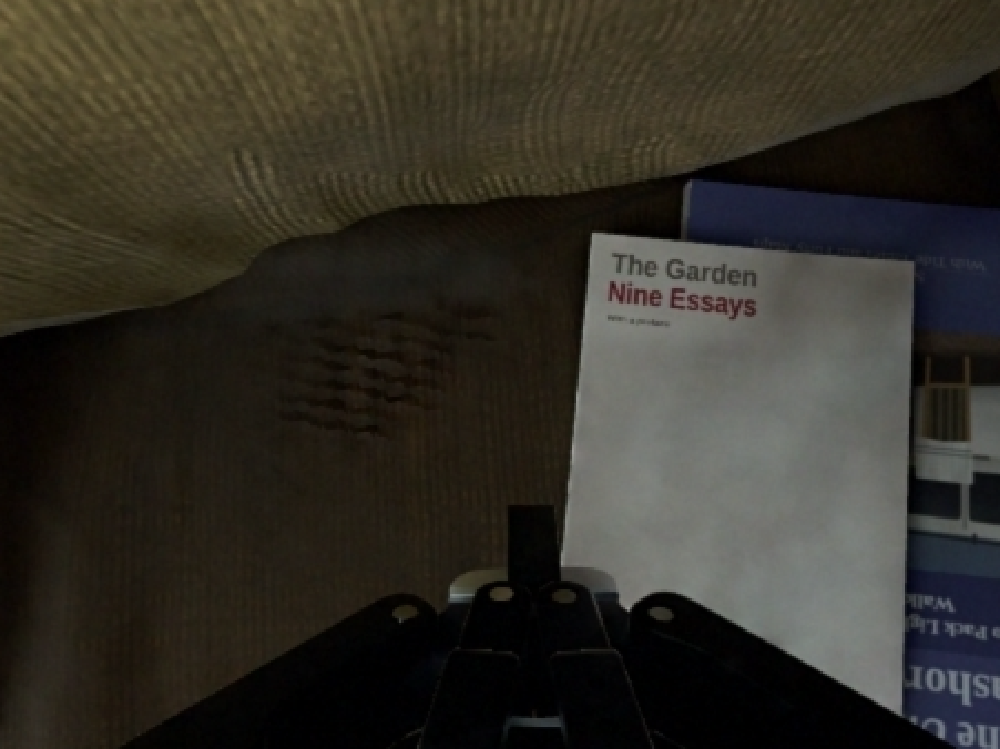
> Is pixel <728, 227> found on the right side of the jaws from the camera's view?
Yes.
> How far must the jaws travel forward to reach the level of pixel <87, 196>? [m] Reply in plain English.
The forward offset of pixel <87, 196> from the gripper's fingertips along the tool axis is 0.033 m.
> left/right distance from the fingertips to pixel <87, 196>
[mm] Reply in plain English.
In the left-right direction, pixel <87, 196> is displaced from the claw by 119 mm left.
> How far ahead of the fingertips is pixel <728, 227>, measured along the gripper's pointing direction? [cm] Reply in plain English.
In the pointing direction, the distance still to close between the jaws and pixel <728, 227> is 13.4 cm.
